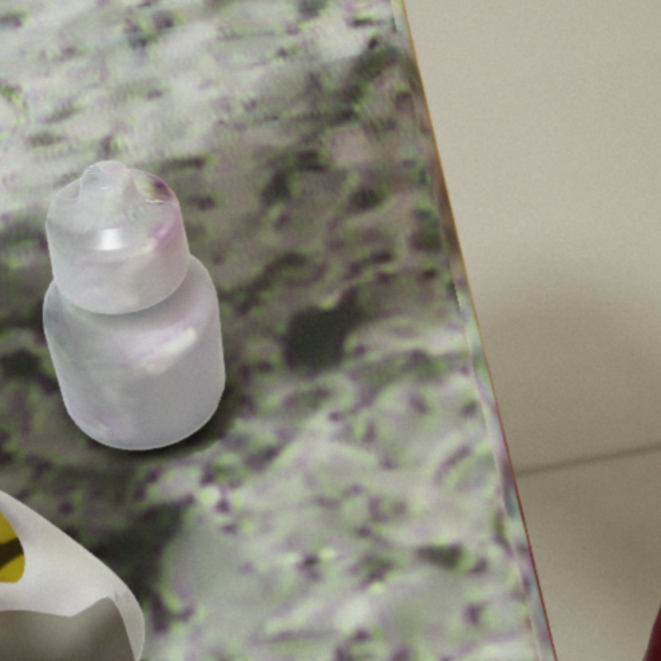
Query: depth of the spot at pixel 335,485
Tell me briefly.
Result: Looks like 45.3 cm.
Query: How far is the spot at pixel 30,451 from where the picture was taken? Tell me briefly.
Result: 46.4 cm.
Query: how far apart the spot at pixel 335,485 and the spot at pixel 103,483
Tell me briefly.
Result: My estimate is 3.9 cm.
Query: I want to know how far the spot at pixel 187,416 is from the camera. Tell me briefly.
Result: It's about 45.8 cm away.
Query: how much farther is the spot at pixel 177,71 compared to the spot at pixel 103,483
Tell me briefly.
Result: 7.6 cm farther.
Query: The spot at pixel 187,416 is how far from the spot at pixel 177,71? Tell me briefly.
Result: That's roughly 10.0 cm.
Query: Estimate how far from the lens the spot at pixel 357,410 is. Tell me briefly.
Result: Depth: 46.5 cm.
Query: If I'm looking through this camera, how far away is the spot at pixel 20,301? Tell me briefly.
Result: About 49.1 cm.
